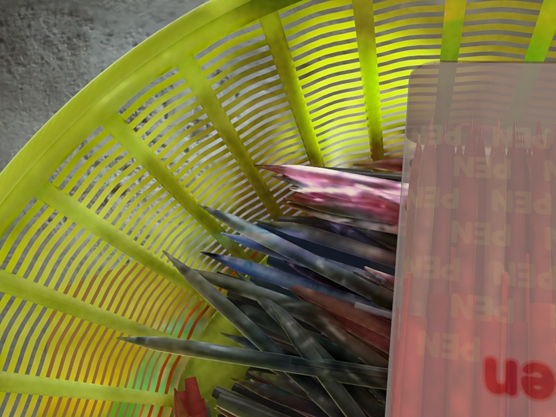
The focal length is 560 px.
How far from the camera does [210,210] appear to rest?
28.1 cm

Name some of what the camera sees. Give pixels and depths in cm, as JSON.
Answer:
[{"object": "blue pen", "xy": [247, 265], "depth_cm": 28.0}, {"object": "yellow-green basket", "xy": [36, 156], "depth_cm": 20.7}]

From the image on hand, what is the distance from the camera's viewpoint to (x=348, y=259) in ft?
0.93

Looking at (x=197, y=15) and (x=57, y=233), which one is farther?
(x=57, y=233)

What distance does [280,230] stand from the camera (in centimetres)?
28.5

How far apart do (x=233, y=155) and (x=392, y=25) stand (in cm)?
9.7

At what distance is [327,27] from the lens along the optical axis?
237mm

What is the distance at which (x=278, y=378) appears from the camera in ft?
0.92

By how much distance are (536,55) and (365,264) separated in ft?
0.40

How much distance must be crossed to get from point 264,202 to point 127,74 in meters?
0.13

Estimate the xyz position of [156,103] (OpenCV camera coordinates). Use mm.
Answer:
(-51, -44, 235)

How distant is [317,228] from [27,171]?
0.452 ft

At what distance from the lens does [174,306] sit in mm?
323

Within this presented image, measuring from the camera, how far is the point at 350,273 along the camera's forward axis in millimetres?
265

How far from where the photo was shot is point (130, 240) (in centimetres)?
26.8

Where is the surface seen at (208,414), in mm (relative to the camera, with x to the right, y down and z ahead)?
(-39, 116, 313)

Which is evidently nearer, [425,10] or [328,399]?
[425,10]

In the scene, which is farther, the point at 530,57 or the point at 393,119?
the point at 393,119
